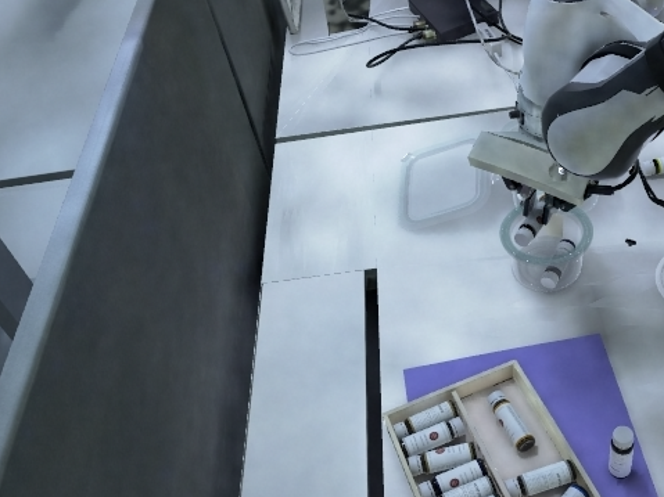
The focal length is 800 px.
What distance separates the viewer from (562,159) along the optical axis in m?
0.738

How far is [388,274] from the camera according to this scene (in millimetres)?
1161

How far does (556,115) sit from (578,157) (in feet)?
0.141

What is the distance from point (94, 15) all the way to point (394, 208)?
1.029 metres

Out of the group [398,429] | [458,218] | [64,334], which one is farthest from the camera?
[458,218]

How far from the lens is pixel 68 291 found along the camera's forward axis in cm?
69.3

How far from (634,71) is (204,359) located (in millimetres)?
609

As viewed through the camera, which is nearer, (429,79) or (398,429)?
(398,429)

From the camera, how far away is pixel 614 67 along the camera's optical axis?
71.6 cm

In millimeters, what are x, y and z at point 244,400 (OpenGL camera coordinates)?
(-122, -214, -1142)

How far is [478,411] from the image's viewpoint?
968 millimetres

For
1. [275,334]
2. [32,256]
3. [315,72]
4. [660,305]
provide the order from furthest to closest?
[315,72]
[32,256]
[275,334]
[660,305]

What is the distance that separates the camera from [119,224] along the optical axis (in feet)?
2.668

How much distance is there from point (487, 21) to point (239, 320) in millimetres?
795

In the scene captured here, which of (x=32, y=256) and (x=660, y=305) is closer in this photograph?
(x=660, y=305)

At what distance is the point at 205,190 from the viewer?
1.101 m

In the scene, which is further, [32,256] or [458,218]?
[32,256]

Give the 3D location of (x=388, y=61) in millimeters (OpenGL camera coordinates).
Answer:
(110, 360, -1549)

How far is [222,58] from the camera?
1279 millimetres

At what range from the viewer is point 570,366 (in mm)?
986

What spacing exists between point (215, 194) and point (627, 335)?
0.588m

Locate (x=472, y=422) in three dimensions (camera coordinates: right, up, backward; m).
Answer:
(0.164, -0.205, -0.931)

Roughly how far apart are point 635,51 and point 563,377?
1.402 feet
